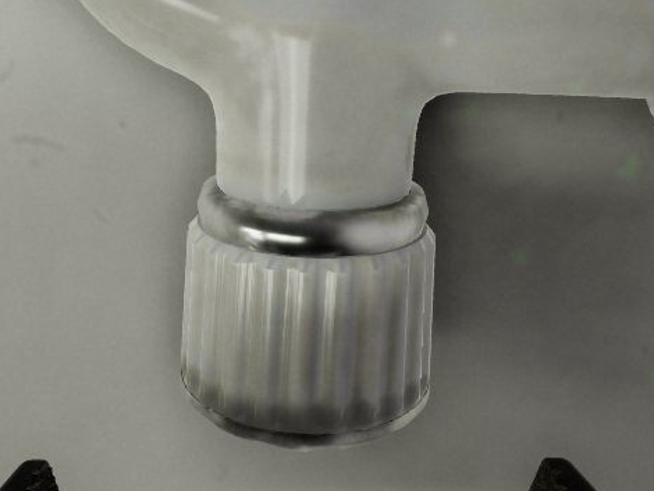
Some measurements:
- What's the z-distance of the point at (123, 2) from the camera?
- The camera sees the point at (123, 2) at a depth of 10 cm.
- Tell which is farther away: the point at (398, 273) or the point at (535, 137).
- Of the point at (398, 273) and the point at (535, 137), the one farther from the camera is the point at (535, 137).
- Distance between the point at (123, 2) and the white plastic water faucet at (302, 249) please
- The distance from the point at (123, 2) to the white plastic water faucet at (302, 249) is 4 cm.
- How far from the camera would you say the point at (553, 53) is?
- In this image, the depth of the point at (553, 53) is roughly 10 cm.
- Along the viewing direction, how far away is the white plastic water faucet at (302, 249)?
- By my estimate, the white plastic water faucet at (302, 249) is 10 cm from the camera.
